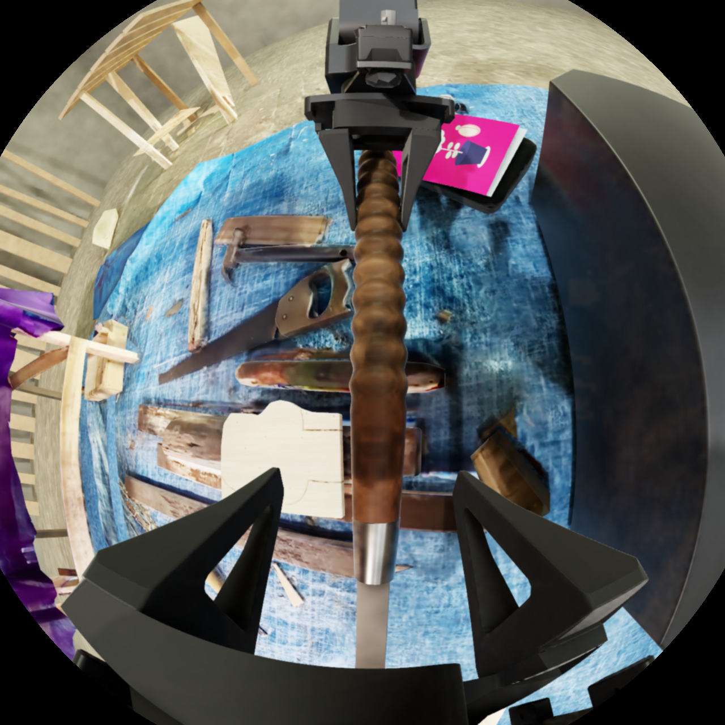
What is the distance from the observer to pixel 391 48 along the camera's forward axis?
0.232 feet

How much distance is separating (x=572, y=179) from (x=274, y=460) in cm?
47.5

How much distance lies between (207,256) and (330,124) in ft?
1.634

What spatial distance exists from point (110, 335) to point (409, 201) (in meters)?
0.841

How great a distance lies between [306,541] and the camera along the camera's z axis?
343 millimetres

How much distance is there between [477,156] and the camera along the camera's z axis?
1.039 feet

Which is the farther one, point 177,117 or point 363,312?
point 177,117

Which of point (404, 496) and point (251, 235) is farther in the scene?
point (251, 235)

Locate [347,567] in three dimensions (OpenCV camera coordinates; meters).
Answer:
(-0.020, 0.275, 0.318)

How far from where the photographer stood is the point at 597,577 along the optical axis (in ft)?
0.098

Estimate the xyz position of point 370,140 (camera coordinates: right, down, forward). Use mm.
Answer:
(7, -176, 181)

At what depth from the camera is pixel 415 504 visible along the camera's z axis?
0.316 metres

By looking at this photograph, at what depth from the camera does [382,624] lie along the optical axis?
0.400 ft

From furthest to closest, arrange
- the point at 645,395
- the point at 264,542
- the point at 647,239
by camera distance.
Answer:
the point at 645,395, the point at 647,239, the point at 264,542

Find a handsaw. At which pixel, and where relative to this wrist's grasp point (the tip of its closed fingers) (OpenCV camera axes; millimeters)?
(301,306), offset (-97, -133, 325)

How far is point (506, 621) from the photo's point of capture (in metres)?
0.047

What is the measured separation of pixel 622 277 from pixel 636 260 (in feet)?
0.086

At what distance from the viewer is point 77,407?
0.386 meters

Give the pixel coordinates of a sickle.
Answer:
[384, 434]
